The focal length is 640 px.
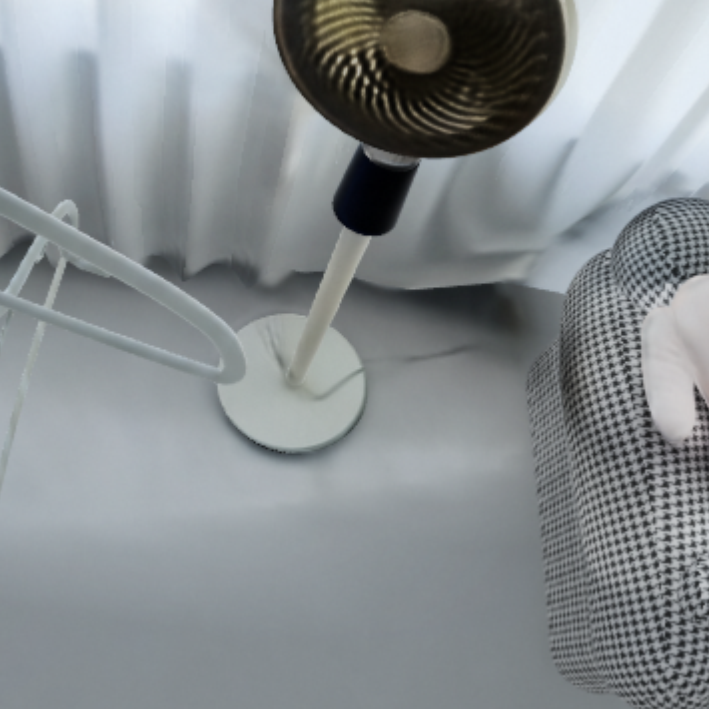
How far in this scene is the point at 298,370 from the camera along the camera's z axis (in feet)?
4.079

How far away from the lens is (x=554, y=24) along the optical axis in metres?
0.446

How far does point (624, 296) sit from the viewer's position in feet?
3.316

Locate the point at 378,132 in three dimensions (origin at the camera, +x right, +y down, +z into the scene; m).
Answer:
(0.022, -0.208, 0.573)

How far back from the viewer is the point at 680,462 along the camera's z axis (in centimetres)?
86.3

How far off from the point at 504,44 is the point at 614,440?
0.662 meters

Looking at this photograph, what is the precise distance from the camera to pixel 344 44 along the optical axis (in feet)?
1.640

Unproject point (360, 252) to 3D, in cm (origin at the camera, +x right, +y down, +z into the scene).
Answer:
(0.8, -14.1, 87.4)

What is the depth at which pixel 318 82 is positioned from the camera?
544 millimetres

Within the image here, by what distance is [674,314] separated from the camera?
897mm

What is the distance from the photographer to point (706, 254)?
0.909 m

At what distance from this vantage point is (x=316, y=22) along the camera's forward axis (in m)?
0.493

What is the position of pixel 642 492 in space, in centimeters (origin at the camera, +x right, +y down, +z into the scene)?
(43.1, 20.9, 87.6)
